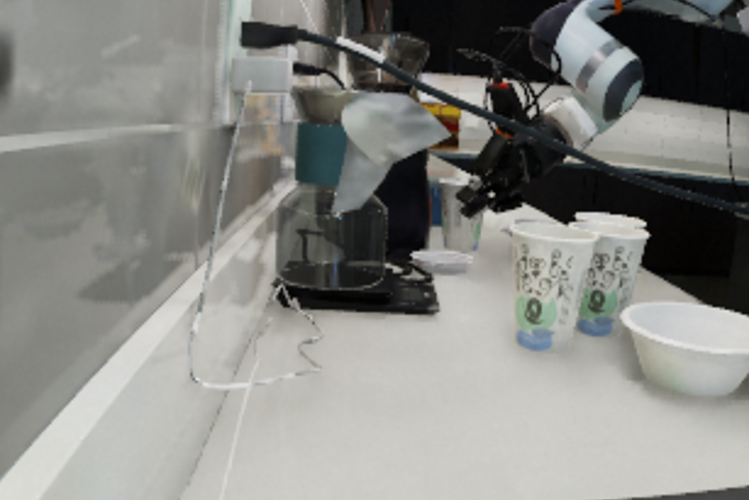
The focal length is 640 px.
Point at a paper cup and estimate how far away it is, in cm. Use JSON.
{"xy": [550, 254], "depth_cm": 58.3}
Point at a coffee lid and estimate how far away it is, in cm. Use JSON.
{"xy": [428, 267], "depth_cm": 90.7}
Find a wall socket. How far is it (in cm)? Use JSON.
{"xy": [237, 3], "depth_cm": 46.5}
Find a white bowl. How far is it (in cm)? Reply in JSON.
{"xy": [684, 362], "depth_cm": 50.1}
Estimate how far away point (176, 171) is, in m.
0.365
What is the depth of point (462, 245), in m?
1.071
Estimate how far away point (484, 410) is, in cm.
48.1
